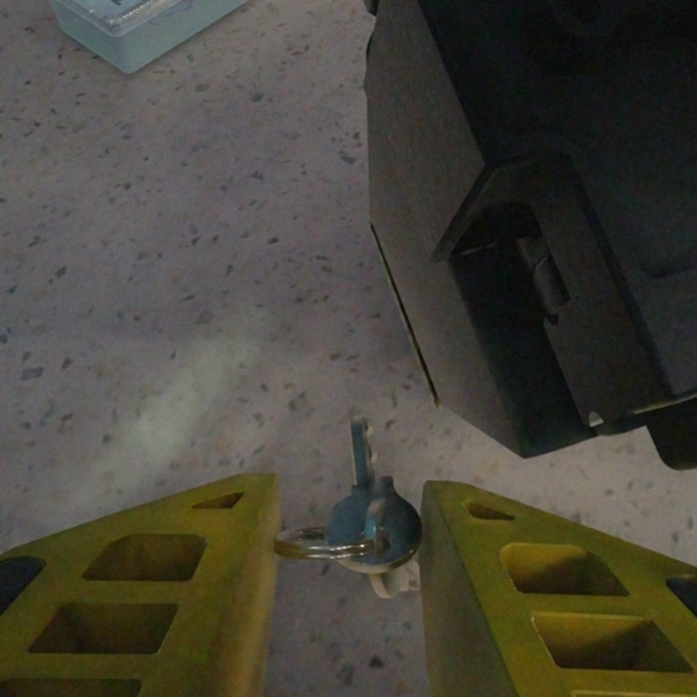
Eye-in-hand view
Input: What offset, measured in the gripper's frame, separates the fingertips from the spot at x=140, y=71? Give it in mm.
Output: left 64 mm, up 42 mm, forward 142 mm
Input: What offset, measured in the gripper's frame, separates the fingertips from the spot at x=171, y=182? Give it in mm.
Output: left 48 mm, up 19 mm, forward 102 mm
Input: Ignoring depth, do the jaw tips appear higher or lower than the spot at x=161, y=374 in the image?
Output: lower
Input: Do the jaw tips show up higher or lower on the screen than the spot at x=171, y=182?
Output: lower
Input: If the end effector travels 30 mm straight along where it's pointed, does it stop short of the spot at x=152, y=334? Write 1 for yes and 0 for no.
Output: 1
